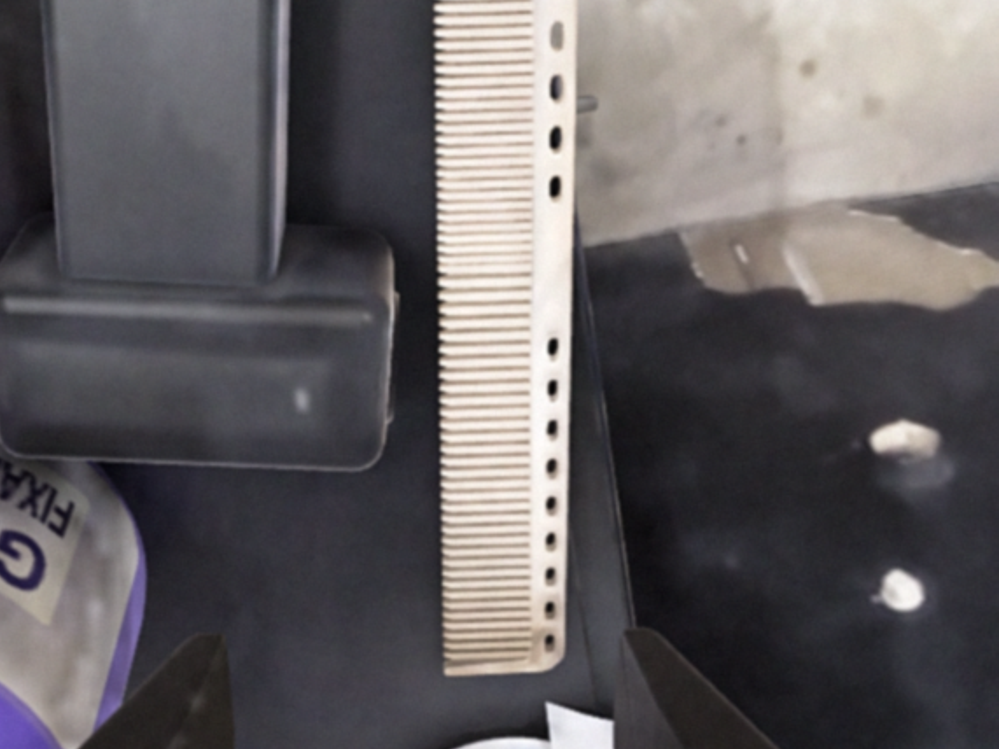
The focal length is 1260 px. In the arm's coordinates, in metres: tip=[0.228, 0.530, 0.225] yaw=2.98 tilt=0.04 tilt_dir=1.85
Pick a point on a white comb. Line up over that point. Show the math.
White comb: pixel (501, 557)
Where the gripper would land: (406, 137)
Error right in the image ~ 0.020 m
Error up in the image ~ -0.100 m
Image right, in the arm's axes = (cos(yaw), sin(yaw)) = (cos(2.98), sin(2.98)) = (-0.987, 0.161)
Image up, in the arm's axes = (-sin(yaw), cos(yaw)) = (-0.161, -0.987)
Move = error right * image right + error up * image up = 0.020 * (-0.987, 0.161) + (-0.100) * (-0.161, -0.987) = (-0.004, 0.102) m
Goal = tip + move = (0.228, 0.530) + (-0.004, 0.102) = (0.224, 0.632) m
Length of the move = sqrt((-0.004)**2 + 0.102**2) = 0.102 m
Already lined up (within 0.02 m)? 0.102 >= 0.02, so no
